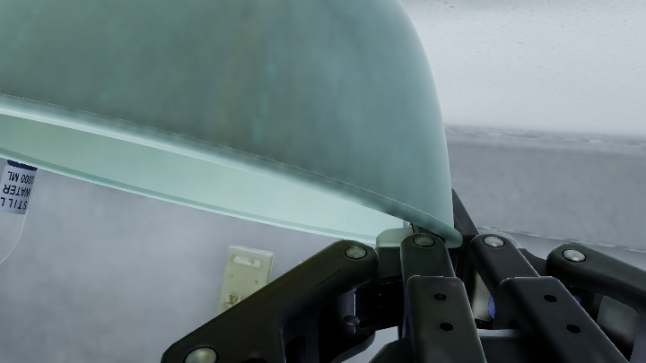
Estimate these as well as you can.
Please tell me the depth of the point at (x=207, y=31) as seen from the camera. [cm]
8.5 centimeters
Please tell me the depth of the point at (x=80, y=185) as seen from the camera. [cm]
80.7 centimeters
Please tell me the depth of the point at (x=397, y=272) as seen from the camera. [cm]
12.1 centimeters
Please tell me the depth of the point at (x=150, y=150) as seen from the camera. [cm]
22.1 centimeters
